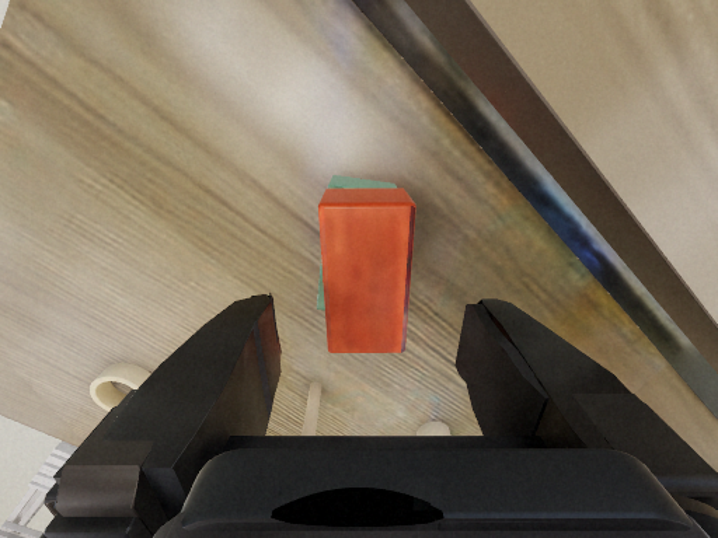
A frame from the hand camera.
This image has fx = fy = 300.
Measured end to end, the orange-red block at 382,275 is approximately 0.063 meters.
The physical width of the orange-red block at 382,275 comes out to 0.030 meters.
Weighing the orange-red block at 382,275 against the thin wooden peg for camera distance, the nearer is the orange-red block.
